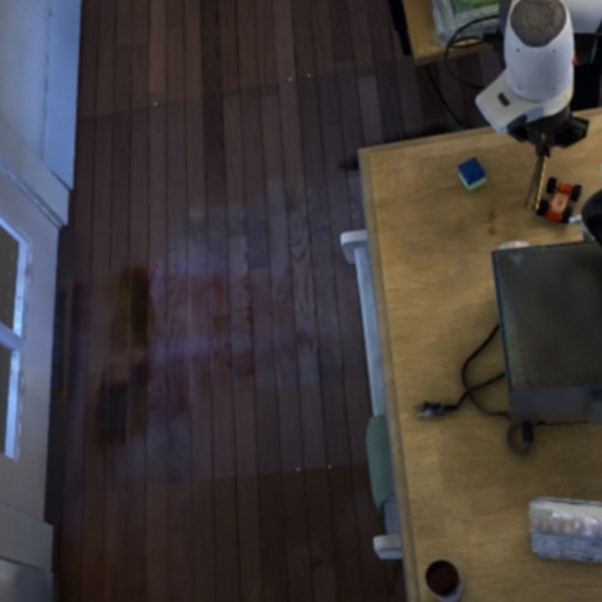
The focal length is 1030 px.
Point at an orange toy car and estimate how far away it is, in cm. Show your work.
Location: (561, 204)
Edges: (550, 221), (565, 184)
Apparent size = √((565 − 550)² + (221 − 184)²) = 40 px
Physical size ≈ 6.3 cm
Depth = focal length × physical size / apparent size = 1030 × 6.3 / 40 = 162.2 cm
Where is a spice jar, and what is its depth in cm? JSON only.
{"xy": [443, 571], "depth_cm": 135.8}
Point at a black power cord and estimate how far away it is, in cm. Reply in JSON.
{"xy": [435, 409], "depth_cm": 154.3}
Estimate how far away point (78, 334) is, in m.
2.816
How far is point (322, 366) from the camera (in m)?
2.600
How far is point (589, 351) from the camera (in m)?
1.338
